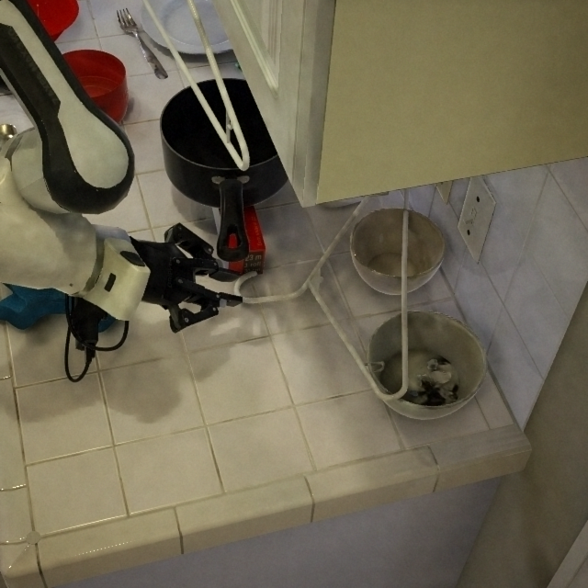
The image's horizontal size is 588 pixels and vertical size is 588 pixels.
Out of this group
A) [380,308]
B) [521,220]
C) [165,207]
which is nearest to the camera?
[521,220]

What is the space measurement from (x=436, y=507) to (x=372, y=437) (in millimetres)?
183

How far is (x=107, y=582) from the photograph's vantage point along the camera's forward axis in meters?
1.228

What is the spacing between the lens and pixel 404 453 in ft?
3.980

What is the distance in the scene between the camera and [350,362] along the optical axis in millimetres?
1294

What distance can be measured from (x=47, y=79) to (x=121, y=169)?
0.113 m

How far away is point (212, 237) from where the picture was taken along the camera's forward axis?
1418 millimetres

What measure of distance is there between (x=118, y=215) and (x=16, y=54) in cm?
47.6

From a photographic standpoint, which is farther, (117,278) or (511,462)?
(511,462)

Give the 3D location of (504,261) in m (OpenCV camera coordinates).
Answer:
(0.249, -0.038, 1.191)

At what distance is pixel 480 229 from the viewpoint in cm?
122.8

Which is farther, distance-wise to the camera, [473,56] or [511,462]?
[511,462]

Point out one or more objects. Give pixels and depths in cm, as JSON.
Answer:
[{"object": "white hanger", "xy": [314, 288], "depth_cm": 131.8}, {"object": "fork", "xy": [153, 65], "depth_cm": 164.4}]

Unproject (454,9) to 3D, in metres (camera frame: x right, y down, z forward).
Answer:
(0.110, -0.195, 0.693)

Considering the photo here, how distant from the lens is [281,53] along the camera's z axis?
2.466 feet

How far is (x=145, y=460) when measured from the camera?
1.190m

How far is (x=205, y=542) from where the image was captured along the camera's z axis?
1.164 m

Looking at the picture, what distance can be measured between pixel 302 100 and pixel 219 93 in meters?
0.735
